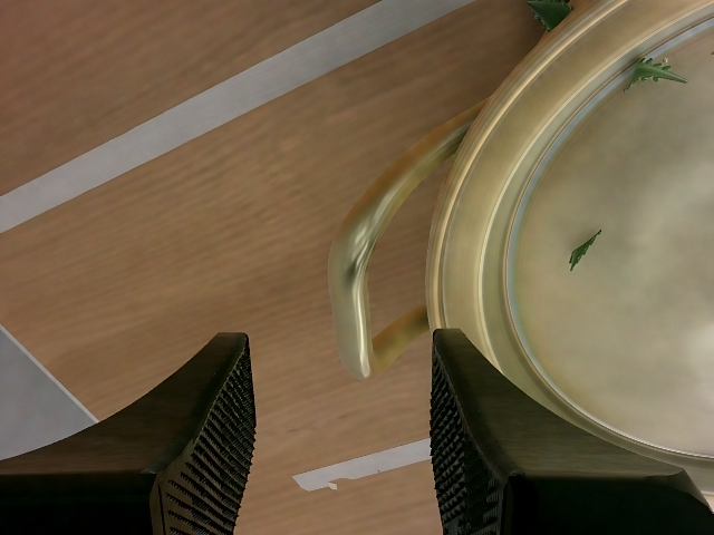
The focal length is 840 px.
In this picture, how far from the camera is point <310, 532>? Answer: 15.0in
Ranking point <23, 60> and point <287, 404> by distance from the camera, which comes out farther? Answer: point <287, 404>
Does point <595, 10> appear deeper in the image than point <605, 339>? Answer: no
